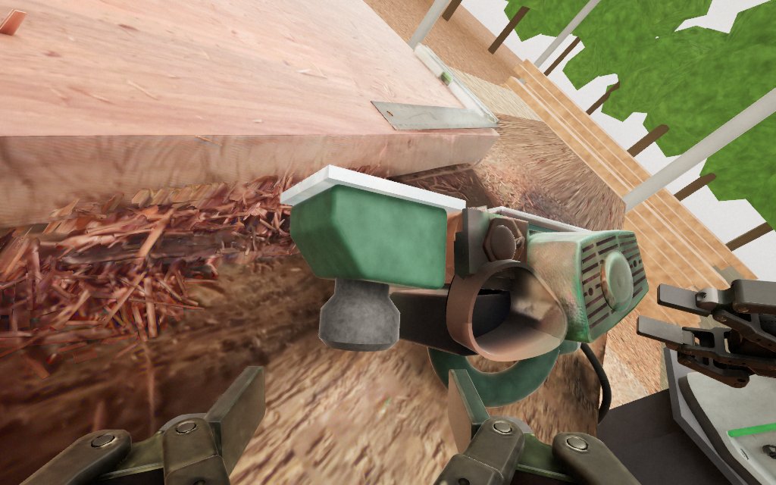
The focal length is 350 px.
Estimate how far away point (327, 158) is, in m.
0.317
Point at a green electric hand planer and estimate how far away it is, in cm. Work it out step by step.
Position in the image: (577, 281)
Opposite edges: (307, 264), (609, 330)
Size in the image = sqrt((609 - 307)^2 + (330 - 264)^2) = 309 px
True size: about 20.7 cm
Depth = focal length * true size / size in the image = 350 * 20.7 / 309 = 23.4 cm
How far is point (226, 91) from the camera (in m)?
0.248
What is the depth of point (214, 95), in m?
0.237
